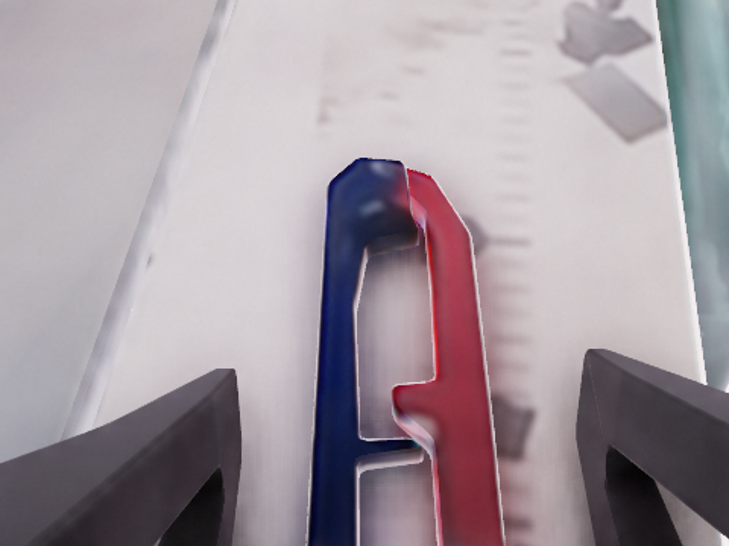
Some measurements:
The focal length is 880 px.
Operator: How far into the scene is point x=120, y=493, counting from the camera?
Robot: Roughly 70 mm
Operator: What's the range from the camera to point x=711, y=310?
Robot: Roughly 311 mm
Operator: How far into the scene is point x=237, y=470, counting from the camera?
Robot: Roughly 119 mm
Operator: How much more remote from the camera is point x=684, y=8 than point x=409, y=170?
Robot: Roughly 98 mm
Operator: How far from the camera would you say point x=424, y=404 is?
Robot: Roughly 127 mm
